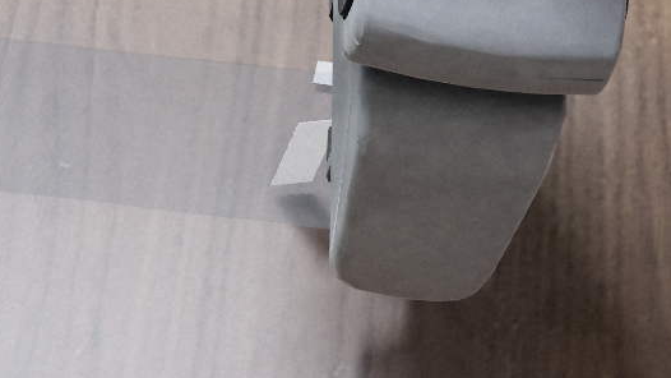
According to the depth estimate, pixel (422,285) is 37.6 in from the camera.
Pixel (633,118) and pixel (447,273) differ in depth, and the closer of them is pixel (447,273).
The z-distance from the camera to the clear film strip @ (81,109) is 43.9 in.
